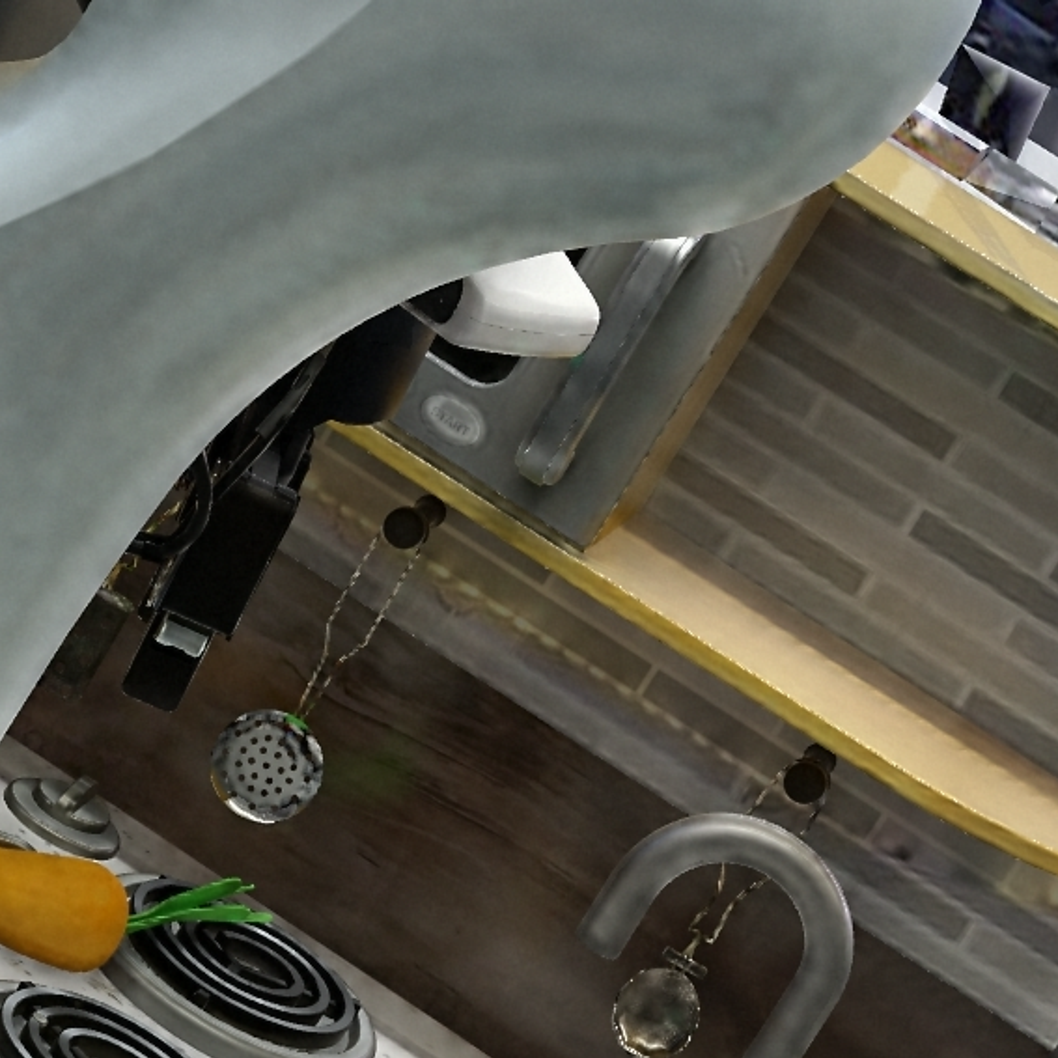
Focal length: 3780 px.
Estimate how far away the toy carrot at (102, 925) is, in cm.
148.2
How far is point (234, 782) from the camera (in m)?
1.56
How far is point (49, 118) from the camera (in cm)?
57.0
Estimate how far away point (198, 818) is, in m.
1.64
